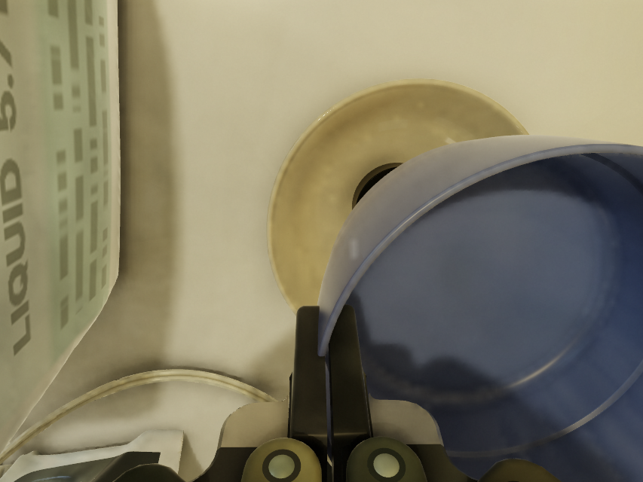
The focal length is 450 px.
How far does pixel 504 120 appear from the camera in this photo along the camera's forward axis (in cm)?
20.4

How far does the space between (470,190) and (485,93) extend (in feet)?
0.452

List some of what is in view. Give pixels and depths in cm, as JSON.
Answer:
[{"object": "iron power cord", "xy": [225, 381], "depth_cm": 28.4}]

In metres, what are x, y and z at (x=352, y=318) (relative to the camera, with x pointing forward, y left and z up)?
(0.102, -0.007, -0.018)

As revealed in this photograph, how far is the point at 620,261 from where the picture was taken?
0.470 ft

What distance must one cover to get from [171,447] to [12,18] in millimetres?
260

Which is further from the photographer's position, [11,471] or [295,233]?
[11,471]

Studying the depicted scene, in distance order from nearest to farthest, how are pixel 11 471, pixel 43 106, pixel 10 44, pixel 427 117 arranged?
1. pixel 10 44
2. pixel 43 106
3. pixel 427 117
4. pixel 11 471

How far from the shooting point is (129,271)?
267 millimetres

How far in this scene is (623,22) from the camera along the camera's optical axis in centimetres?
24.2

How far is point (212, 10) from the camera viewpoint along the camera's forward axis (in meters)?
0.226

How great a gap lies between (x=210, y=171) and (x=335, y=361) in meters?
0.185

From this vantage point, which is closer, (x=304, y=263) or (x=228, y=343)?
(x=304, y=263)

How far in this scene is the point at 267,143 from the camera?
0.249 meters

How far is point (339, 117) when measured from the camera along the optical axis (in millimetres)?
212

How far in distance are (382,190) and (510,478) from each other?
0.066 metres

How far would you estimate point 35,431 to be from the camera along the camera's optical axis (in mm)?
259

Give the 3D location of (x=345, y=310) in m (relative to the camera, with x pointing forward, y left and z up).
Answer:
(0.104, -0.006, -0.016)
